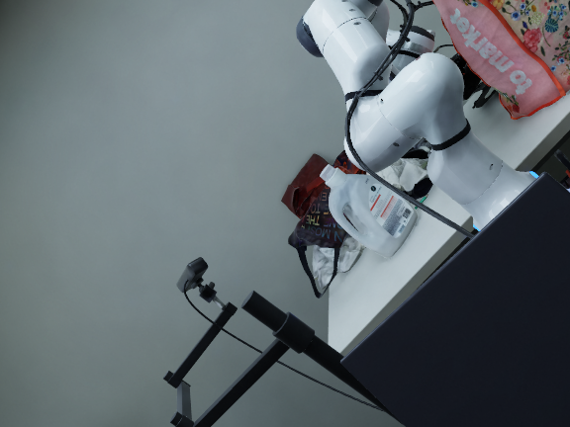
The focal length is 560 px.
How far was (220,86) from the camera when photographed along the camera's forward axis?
6.700ft

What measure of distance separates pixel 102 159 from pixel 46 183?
0.26 meters

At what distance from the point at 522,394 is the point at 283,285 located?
1.66 meters

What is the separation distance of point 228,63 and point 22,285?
4.244 feet

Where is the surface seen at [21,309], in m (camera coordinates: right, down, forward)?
(-1.140, 0.417, 2.407)

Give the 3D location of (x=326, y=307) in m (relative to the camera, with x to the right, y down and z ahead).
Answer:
(0.167, 0.385, 2.279)

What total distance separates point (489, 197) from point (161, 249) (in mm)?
1543

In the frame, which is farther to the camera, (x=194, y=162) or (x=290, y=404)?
(x=290, y=404)

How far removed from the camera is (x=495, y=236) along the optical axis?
0.60 meters

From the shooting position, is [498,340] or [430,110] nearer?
[498,340]

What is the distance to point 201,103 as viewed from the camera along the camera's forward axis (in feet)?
6.78

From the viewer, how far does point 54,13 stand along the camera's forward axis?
6.601 ft

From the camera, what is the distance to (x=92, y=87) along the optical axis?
6.834 feet

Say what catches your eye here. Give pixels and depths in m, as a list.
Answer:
- translucent white jug [372,212]: 1.578 m
- off-white cloth [416,175]: 1.721 m
- dark red bag [323,234]: 1.815 m

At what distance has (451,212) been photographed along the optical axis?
144.8cm

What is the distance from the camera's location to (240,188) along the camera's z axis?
2154mm

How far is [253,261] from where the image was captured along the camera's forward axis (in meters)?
2.24

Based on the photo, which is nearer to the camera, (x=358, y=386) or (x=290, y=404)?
(x=358, y=386)
